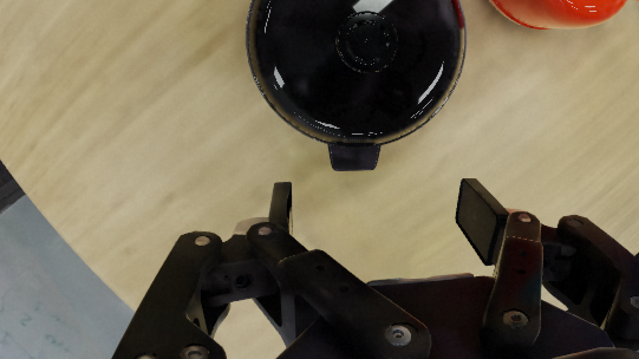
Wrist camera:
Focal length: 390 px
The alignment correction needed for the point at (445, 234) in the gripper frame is 0.092 metres to the right and 0.102 metres down.
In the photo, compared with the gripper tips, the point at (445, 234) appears lower.
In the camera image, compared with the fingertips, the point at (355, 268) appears lower.
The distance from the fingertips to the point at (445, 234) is 0.183 metres.
